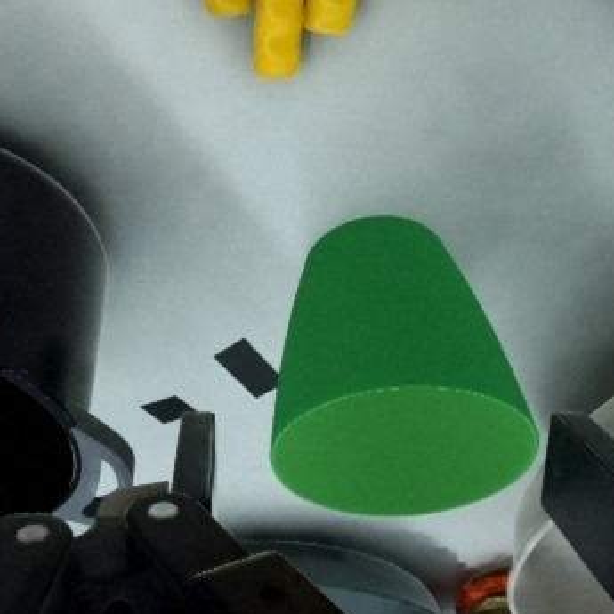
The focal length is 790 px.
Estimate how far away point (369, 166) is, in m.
0.251
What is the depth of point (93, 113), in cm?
23.8
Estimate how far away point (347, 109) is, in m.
0.235
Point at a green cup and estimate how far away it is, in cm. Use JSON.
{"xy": [440, 420], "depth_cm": 27.2}
